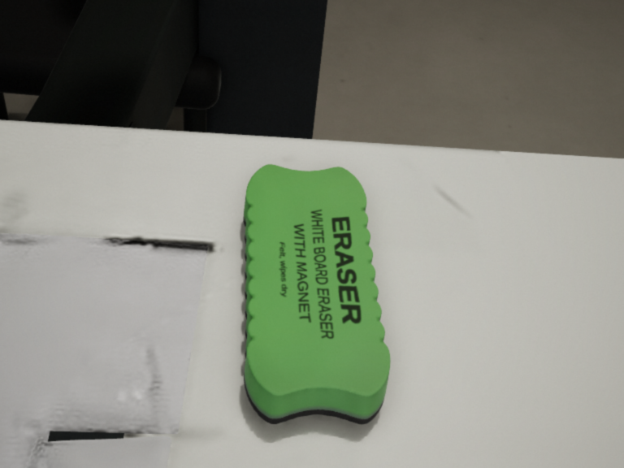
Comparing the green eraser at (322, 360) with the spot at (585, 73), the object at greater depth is the spot at (585, 73).
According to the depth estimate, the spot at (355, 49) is 183.3cm from the camera.
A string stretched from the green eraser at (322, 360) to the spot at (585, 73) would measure 168.7cm.
